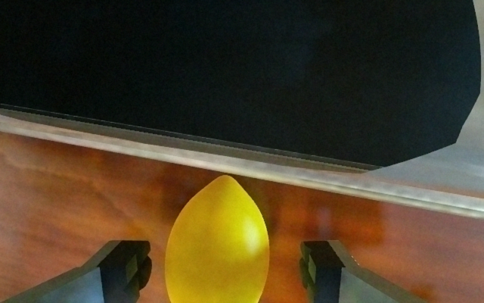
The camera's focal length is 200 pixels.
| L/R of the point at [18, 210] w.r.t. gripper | left |
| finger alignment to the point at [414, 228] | right: 86 mm, up: 6 mm |
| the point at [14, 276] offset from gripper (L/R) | left: 125 mm |
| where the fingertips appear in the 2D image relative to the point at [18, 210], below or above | below |
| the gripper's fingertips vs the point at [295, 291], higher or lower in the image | higher |
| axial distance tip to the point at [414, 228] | 9 mm |
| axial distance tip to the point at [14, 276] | 27 mm |
